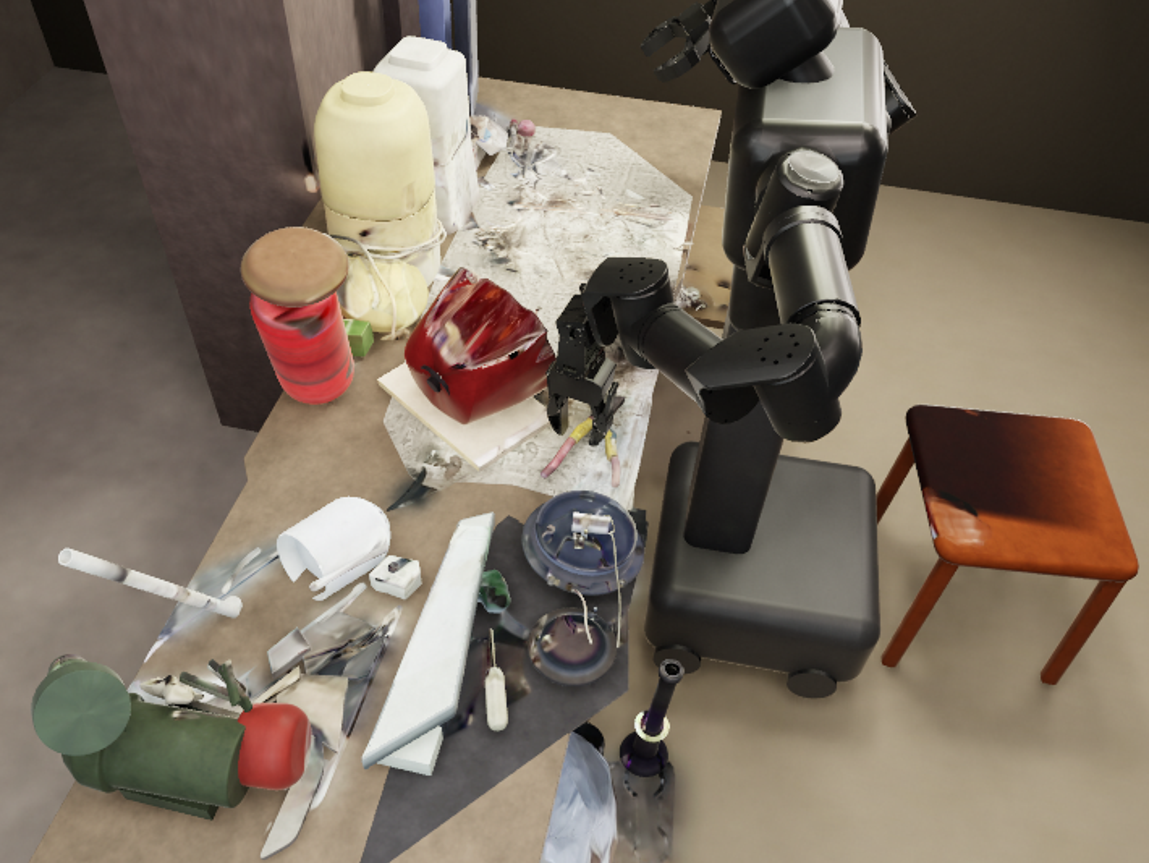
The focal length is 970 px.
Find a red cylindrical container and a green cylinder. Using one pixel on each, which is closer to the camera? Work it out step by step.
Red cylindrical container: at (275, 269), depth ~ 133.2 cm
Green cylinder: at (235, 747), depth ~ 105.7 cm
Depths: 105.7 < 133.2
Closer: green cylinder
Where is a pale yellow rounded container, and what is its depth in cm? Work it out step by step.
Location: (400, 263)
Opposite edges: (361, 71), (401, 328)
Size in the image = sqrt((401 - 361)**2 + (328 - 71)**2) = 260 px
Physical size ~ 40.4 cm
Depth = focal length * physical size / size in the image = 970 * 40.4 / 260 = 150.7 cm
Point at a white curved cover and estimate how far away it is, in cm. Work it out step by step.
Location: (326, 548)
Opposite edges: (288, 575), (385, 515)
Size in the image = sqrt((385 - 288)**2 + (575 - 515)**2) = 114 px
Physical size ~ 15.7 cm
Depth = focal length * physical size / size in the image = 970 * 15.7 / 114 = 133.6 cm
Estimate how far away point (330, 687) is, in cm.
122.0
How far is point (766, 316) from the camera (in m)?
1.49
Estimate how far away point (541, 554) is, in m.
1.32
